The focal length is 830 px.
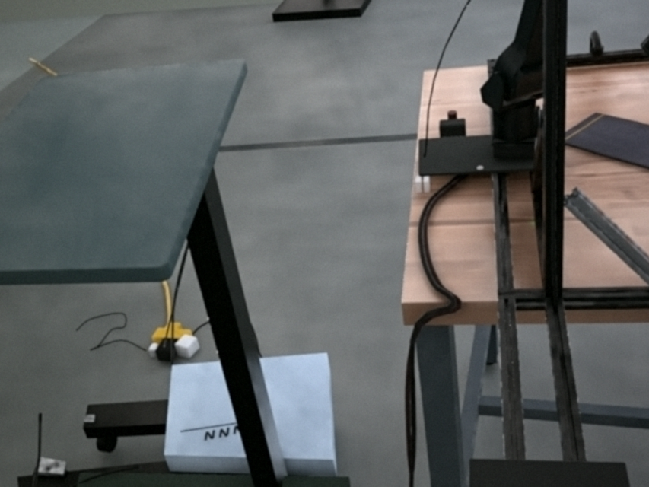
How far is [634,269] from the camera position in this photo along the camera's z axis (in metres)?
0.952

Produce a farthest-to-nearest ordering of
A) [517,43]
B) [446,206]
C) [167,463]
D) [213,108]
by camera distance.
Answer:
[167,463] > [213,108] > [446,206] > [517,43]

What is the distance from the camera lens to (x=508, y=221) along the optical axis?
3.745 ft

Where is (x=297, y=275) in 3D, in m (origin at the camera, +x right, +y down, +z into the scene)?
(-0.080, 0.095, 2.493)

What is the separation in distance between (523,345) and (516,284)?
1.093 m

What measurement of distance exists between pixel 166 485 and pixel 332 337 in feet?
2.239

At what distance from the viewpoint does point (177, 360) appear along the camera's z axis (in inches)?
87.91

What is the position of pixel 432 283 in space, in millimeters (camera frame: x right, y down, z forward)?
(138, 51, 1065)

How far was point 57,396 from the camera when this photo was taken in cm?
217.4

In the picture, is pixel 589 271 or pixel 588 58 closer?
pixel 589 271

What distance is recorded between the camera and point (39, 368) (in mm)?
2286

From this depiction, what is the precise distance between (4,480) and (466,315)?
1.380 meters

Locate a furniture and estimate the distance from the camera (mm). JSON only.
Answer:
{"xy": [106, 148], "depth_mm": 1343}

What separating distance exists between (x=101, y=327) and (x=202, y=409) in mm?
709

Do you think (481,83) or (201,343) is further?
(201,343)

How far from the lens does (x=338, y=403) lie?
201.0 centimetres

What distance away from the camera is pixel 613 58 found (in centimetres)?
157.6

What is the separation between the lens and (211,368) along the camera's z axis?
6.339 ft
